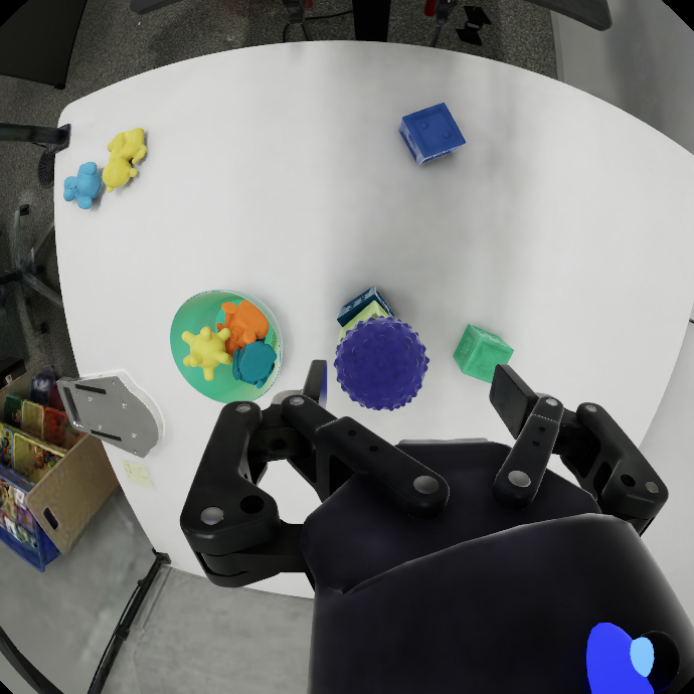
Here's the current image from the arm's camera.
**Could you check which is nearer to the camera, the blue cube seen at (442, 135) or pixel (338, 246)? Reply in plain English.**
Closer: the blue cube seen at (442, 135)

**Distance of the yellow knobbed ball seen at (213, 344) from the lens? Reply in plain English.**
Looks like 0.381 m.

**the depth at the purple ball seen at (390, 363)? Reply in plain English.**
Close to 0.254 m.

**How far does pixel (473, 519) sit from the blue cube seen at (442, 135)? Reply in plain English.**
Around 0.365 m.

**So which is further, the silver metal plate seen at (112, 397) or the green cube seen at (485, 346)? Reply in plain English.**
the silver metal plate

